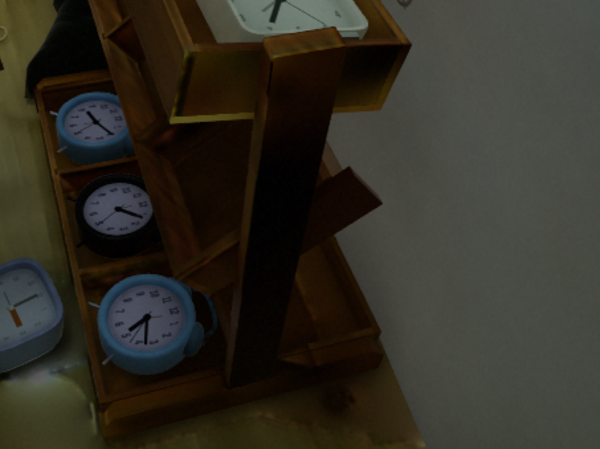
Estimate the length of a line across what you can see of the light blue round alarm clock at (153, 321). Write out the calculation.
Real span ≈ 11.0 cm
Edges: (99, 335), (214, 307)
Span in pixels = sqrt((214 - 99)^2 + (335 - 307)^2) = 118 px
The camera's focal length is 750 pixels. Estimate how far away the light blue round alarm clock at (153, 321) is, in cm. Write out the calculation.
Depth = focal length * real span / span in pixels = 750 * 11.0 / 118 = 69.9 cm
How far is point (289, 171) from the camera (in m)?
0.426
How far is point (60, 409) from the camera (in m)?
0.655
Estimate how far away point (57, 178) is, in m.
0.777
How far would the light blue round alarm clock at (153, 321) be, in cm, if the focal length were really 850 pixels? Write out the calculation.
Depth = focal length * real span / span in pixels = 850 * 11.0 / 118 = 79.2 cm
